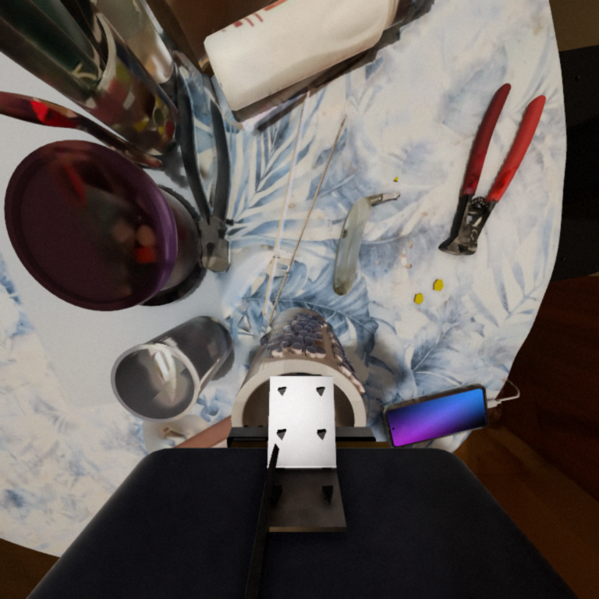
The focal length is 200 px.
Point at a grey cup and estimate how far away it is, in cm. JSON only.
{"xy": [182, 374], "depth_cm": 25.8}
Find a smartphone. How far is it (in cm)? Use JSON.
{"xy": [444, 419], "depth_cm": 30.4}
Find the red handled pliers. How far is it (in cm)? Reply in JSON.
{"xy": [469, 243], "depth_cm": 24.7}
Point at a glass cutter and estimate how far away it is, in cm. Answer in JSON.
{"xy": [355, 217], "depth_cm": 23.1}
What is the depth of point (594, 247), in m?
0.57
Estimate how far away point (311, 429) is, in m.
0.08
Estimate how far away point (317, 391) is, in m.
0.08
